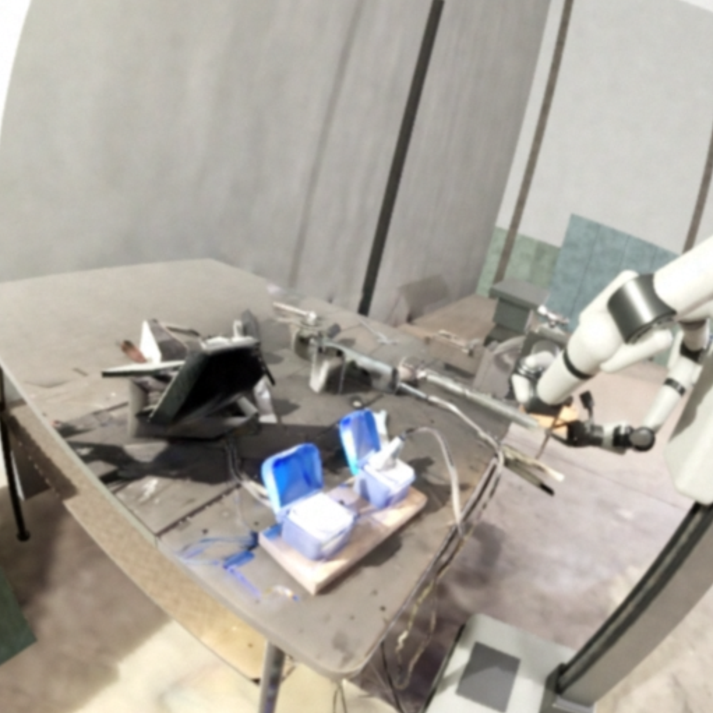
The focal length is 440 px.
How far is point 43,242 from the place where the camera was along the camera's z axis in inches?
43.67

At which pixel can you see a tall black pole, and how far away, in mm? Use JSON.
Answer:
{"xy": [410, 110], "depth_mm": 1942}

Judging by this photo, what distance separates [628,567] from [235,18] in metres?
2.97

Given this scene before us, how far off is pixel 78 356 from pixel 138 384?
0.33m

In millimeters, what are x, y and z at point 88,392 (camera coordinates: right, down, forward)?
(-441, 57, 633)

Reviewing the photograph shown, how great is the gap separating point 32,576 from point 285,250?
6.295 feet

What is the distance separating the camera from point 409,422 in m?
0.80

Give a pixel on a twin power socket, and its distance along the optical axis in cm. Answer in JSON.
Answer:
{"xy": [373, 512], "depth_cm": 52.1}

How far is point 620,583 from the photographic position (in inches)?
61.71

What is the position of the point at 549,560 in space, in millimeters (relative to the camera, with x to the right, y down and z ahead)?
(850, 903, 1683)

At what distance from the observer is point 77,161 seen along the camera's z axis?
43.31 inches

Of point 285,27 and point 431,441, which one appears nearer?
point 431,441

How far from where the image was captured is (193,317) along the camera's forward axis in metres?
1.05

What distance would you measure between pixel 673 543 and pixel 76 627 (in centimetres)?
155.2

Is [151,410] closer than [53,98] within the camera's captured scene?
Yes

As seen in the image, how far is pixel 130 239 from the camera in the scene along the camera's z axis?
1.42 meters

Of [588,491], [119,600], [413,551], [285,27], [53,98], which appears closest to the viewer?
[413,551]

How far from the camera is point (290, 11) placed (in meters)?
1.54

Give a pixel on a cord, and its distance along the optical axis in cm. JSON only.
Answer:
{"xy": [458, 514], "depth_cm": 55.0}

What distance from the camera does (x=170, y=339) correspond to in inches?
23.00
